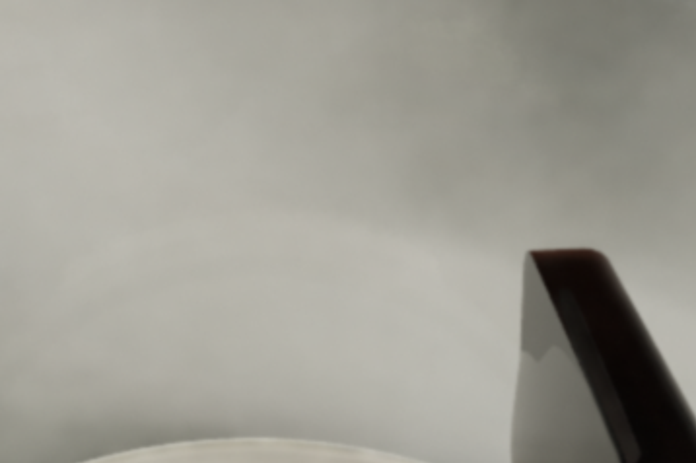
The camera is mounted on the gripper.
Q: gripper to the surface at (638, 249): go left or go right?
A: Right
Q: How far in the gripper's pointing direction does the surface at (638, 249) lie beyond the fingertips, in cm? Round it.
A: 10 centimeters
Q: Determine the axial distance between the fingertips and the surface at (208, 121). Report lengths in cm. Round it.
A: 11 centimeters
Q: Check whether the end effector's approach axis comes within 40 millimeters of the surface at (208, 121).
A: Yep
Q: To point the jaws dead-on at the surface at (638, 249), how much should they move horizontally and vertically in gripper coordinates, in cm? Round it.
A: Right by 7 centimeters / down by 4 centimeters
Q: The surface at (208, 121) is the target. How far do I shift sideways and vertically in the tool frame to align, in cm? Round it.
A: Left by 1 centimeter and down by 2 centimeters
